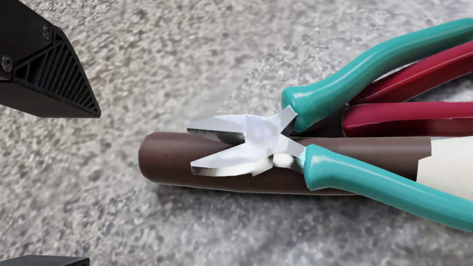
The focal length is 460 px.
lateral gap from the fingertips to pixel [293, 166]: Right by 9.4 cm
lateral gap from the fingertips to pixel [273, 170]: Right by 8.6 cm
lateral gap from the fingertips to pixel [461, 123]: Right by 16.4 cm
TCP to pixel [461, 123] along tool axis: 0.9 cm
